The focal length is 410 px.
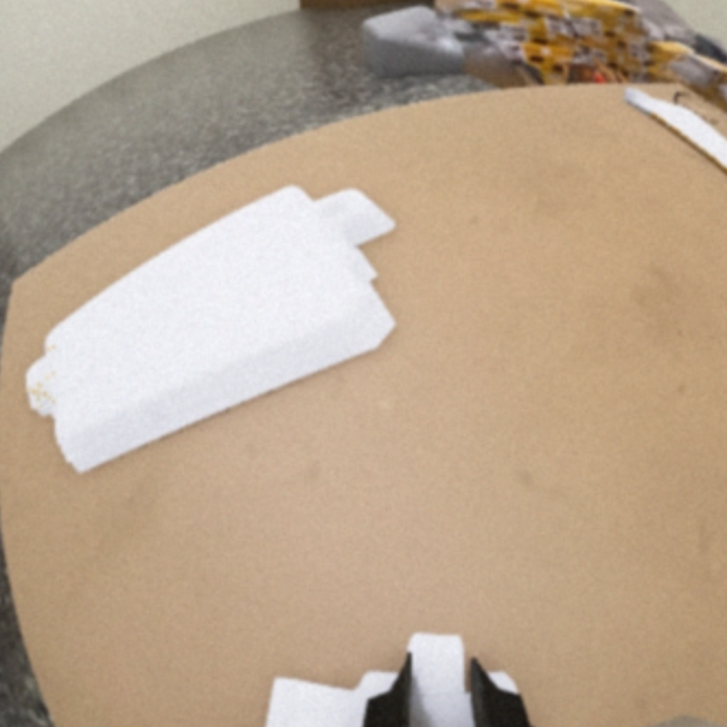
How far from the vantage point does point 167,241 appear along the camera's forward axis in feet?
0.902

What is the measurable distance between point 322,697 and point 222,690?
44mm

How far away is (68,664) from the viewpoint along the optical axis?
124 millimetres

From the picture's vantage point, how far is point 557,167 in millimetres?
295

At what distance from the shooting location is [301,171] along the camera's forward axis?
307 millimetres

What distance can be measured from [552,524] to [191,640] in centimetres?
16.3

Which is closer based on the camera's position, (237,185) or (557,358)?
(557,358)

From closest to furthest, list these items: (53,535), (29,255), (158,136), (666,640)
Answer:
(666,640)
(53,535)
(29,255)
(158,136)

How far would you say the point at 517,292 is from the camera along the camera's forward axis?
0.218 meters

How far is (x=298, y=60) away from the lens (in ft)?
3.719

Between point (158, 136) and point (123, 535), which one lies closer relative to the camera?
point (123, 535)

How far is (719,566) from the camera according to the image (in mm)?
120

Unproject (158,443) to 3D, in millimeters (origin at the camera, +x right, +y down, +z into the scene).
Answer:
(-105, 39, 187)

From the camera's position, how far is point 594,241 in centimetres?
24.0

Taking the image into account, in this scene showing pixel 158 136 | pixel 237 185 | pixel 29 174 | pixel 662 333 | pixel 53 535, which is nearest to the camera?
pixel 53 535

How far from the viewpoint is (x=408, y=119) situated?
0.352m

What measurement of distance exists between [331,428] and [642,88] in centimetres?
72.4

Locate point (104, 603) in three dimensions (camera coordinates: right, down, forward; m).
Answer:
(-0.128, 0.109, 0.143)

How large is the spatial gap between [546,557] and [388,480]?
0.245 feet

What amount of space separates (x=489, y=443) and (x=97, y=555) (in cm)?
19.9

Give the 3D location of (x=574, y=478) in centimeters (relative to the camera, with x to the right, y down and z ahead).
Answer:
(9.2, 5.1, 15.7)

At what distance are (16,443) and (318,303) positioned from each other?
8.58 inches

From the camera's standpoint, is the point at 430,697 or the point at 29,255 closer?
the point at 430,697
